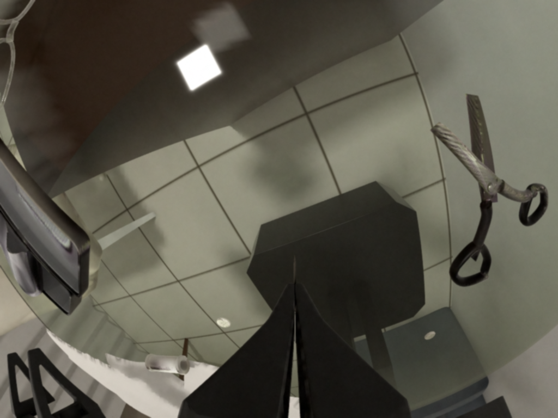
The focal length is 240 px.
Checking: how far is the black handled scissors at pixel [483, 167] from the white thread spool at pixel [171, 362] (cm)? Number only.

30.9

Which has the larger distance to the camera, the white thread spool at pixel [171, 362] or the black handled scissors at pixel [483, 167]?

white thread spool

Please tell me the depth of pixel [291, 313] as seen from the camera. Report lengths in cm. Number only.

7.5

From where this photo was taken, how far away is pixel [516, 192] (cm)? Number only.

10.8

is pixel [30, 216] nearer to camera compared to pixel [472, 133]

No

what's the real distance pixel [291, 313] to pixel [340, 409]
Report lengths in cm. Number only.

4.3

Let me know the depth of pixel [16, 225]. Report lengths in cm. Number only.

12.5

What distance is pixel [340, 409] from the camera at (cm)? Number only.

3.3

